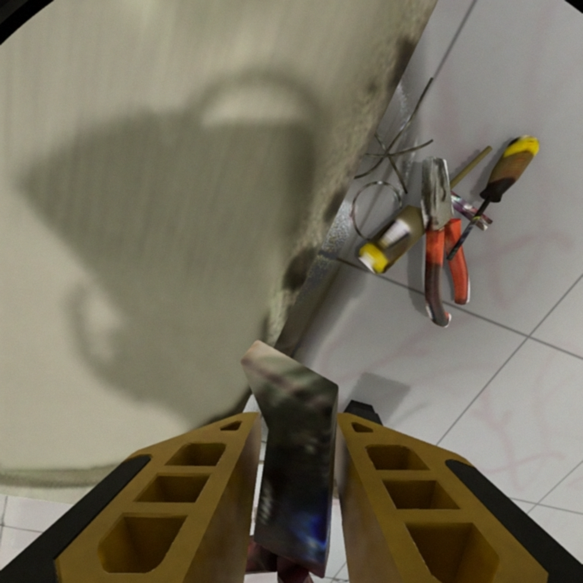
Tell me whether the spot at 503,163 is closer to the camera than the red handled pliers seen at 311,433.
no

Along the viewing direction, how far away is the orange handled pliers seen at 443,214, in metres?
0.288 m from the camera.

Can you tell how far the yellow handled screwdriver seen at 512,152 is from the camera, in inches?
Roughly 11.3 in.

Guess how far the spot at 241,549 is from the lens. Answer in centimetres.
Roughly 6.8 cm from the viewpoint.

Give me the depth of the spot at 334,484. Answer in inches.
The spot at 334,484 sits about 17.7 in away.

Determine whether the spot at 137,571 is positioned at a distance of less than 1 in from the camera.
no

